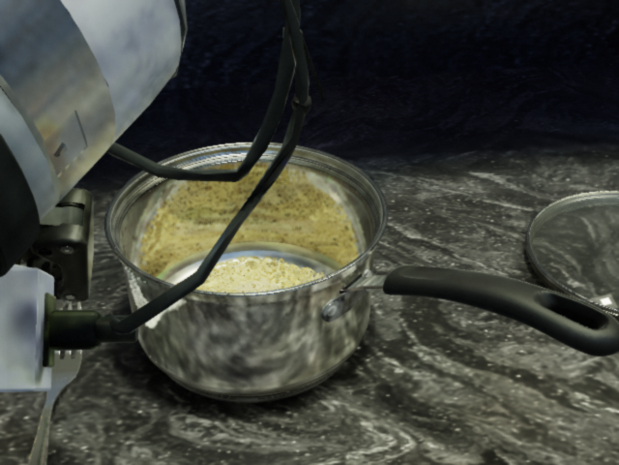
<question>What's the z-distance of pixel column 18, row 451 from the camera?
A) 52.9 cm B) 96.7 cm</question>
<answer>A</answer>
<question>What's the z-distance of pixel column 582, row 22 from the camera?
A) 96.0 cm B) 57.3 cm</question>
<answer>A</answer>
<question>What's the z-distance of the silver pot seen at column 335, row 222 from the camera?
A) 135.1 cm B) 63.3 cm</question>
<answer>B</answer>
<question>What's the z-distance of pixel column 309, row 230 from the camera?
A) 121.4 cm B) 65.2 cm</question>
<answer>B</answer>
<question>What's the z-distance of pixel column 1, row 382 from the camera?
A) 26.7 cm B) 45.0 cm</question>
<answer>A</answer>
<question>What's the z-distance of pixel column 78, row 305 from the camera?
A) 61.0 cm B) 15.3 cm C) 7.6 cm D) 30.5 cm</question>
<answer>A</answer>
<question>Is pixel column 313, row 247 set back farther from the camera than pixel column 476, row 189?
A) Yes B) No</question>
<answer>B</answer>
